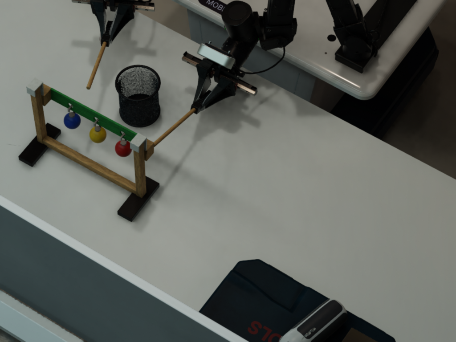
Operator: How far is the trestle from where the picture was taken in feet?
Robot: 9.7 ft
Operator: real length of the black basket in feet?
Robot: 0.4 ft
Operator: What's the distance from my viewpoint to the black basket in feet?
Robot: 10.0 ft
